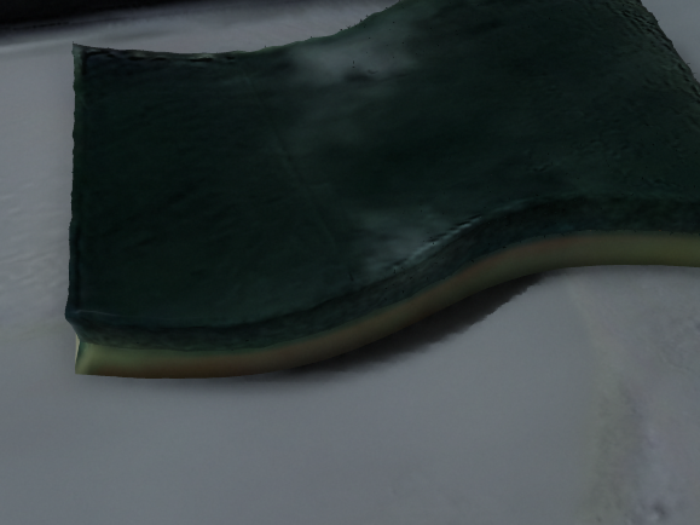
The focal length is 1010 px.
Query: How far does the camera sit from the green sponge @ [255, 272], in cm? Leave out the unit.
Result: 15.2
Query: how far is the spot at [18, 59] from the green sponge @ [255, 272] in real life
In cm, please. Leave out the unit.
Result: 9.1
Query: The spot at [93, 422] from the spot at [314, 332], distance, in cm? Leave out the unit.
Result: 3.6
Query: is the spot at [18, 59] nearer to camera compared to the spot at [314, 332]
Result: no
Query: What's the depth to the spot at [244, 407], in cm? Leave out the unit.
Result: 15.5
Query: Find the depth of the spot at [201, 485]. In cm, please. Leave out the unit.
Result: 14.6
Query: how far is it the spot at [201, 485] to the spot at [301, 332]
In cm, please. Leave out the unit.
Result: 2.6
